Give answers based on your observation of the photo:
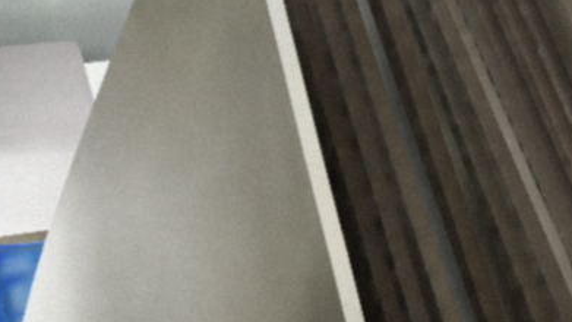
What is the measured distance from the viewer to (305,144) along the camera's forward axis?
11.7 centimetres

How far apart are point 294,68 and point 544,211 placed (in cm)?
4.1

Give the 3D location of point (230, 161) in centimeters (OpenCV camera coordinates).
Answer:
(-0.7, 0.0, 13.7)

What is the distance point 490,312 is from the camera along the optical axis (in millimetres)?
137

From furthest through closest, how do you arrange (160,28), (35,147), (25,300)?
(25,300), (35,147), (160,28)

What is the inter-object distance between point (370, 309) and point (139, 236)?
0.049 m

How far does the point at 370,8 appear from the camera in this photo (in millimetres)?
159

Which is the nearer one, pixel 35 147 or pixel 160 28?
pixel 160 28

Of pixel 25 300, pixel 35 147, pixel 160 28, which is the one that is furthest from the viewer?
pixel 25 300

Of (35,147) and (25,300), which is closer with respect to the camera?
(35,147)

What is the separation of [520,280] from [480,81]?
0.028m

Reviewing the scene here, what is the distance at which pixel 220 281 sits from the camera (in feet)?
0.472

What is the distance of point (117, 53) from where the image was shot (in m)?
0.188

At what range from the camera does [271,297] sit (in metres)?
0.127

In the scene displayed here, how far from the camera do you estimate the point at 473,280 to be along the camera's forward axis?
5.46 inches

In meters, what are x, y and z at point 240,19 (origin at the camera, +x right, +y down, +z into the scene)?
(-0.005, -0.016, 0.131)

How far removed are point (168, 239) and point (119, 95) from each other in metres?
0.034

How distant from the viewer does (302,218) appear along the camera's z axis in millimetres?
118

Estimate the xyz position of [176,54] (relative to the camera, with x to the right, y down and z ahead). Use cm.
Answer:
(-1.5, -1.4, 15.6)

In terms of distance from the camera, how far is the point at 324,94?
0.514 ft

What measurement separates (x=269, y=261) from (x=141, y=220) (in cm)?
5.6
